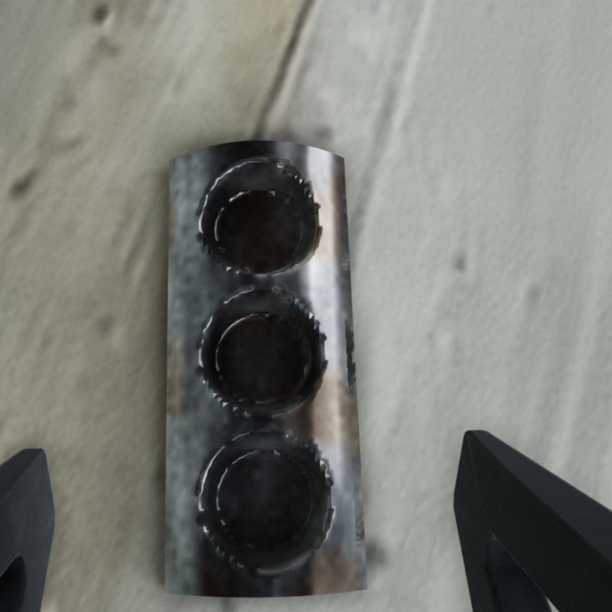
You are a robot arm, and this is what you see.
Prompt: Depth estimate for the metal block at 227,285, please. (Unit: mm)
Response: 125 mm

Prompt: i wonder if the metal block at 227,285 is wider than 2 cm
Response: Yep

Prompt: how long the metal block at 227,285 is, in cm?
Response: 7.4 cm

